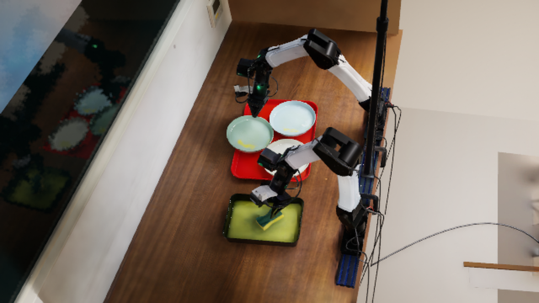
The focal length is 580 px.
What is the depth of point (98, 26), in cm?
173.2
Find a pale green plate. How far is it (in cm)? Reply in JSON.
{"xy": [239, 135], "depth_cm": 227.9}
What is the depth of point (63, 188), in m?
1.668
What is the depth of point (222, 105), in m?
2.421
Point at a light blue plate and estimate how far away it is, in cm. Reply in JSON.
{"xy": [302, 114], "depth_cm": 233.5}
